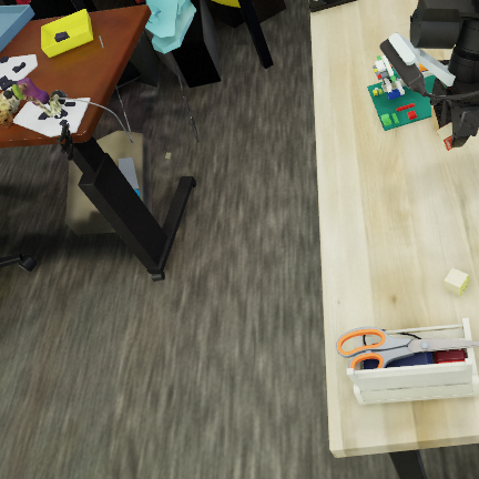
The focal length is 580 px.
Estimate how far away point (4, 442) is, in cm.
200.5
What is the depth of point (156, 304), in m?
2.212
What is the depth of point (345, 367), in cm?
95.2
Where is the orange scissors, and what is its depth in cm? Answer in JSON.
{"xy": [390, 347], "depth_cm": 88.6}
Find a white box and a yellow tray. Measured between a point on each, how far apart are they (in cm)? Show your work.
White box: at (444, 374), depth ≈ 78.5 cm
Yellow tray: at (71, 36), depth ≈ 203.3 cm
Offset in the image plane ≈ 135.2 cm
Depth offset = 203.3 - 78.5 = 124.8 cm
Straight-line distance = sqrt(offset in the image plane^2 + depth offset^2) = sqrt(135.2^2 + 124.8^2) = 184.0 cm
